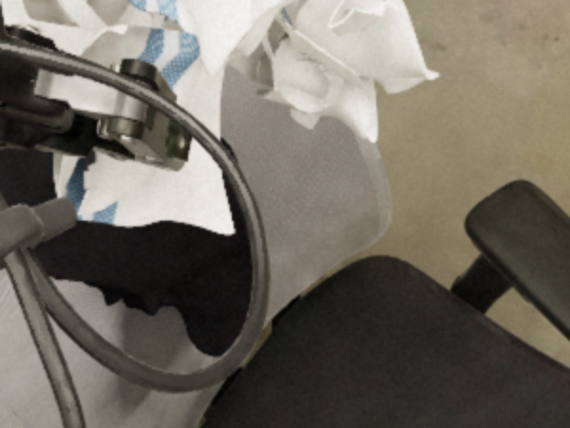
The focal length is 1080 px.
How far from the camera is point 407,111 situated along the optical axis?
74.40 inches

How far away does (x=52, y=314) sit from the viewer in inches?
8.79

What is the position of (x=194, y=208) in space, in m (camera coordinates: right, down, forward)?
(-0.039, -0.003, 0.471)

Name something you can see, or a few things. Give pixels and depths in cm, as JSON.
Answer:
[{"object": "white cloth", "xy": [289, 19], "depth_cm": 48.7}]

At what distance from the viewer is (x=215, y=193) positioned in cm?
48.4

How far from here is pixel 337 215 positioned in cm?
112.1

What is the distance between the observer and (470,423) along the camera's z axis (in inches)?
50.08

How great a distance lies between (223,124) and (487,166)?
101.3cm

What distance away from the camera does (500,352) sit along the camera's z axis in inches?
50.54

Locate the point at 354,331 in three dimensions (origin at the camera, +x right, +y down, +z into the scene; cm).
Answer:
(8.5, 14.4, 132.1)

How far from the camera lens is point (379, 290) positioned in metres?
1.337

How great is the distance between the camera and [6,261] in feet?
0.717
